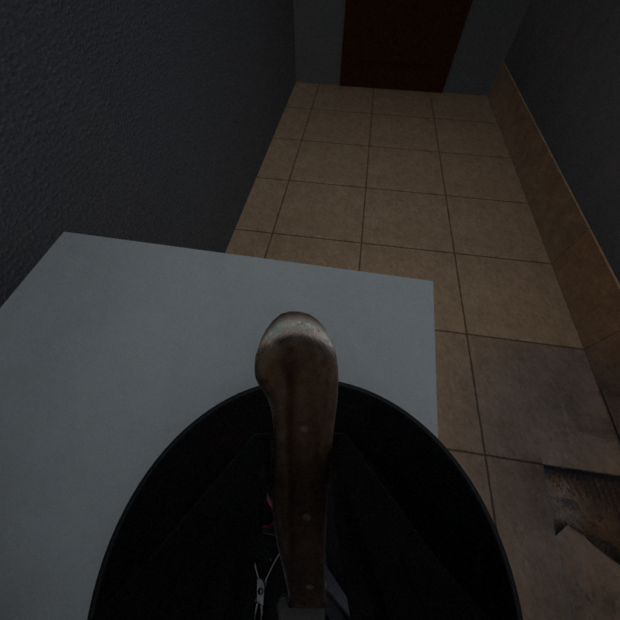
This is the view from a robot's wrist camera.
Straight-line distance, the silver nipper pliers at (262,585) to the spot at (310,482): 25.0 centimeters.
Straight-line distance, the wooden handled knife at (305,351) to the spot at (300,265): 38.1 centimeters.
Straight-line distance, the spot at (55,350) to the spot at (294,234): 121.5 centimeters.
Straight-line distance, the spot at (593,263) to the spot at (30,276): 166.9 centimeters.
